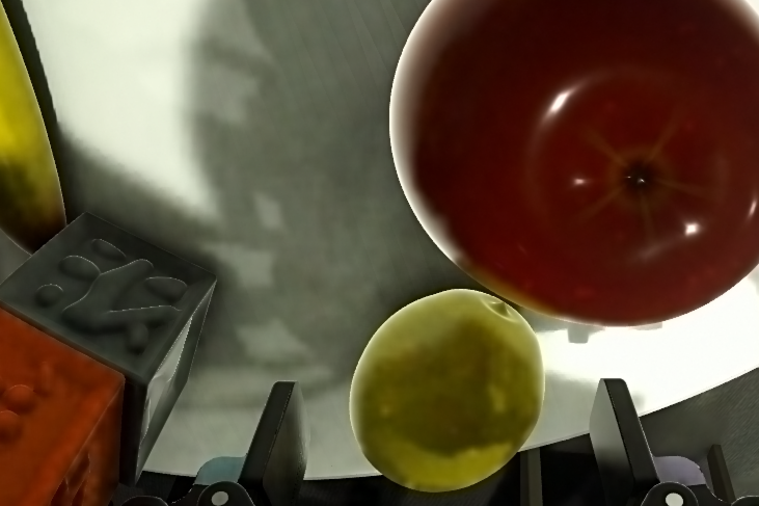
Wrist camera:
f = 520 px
Q1. Report fingertip-to-pixel column 71, row 140 range. (Unit: centimetres)
A1. About 14.3 centimetres from pixel column 71, row 140.

